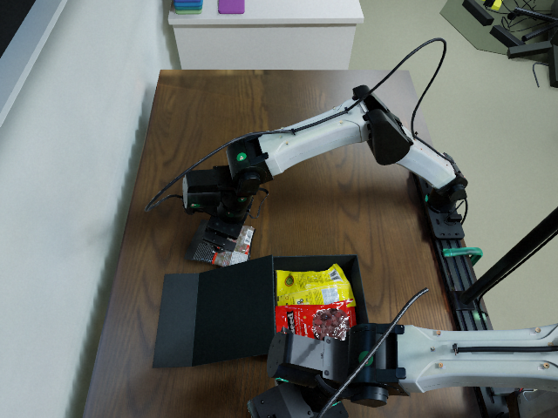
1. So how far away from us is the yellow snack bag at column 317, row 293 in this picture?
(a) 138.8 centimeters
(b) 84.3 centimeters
b
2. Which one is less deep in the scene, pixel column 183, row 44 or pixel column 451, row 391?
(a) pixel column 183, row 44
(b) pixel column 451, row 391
b
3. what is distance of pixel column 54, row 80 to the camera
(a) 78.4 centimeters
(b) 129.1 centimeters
a
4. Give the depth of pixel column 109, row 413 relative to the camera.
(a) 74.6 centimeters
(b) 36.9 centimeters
a
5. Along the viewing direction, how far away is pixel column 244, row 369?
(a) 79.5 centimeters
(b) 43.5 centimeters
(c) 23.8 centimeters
a
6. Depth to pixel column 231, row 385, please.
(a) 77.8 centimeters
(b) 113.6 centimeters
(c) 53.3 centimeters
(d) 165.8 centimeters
a
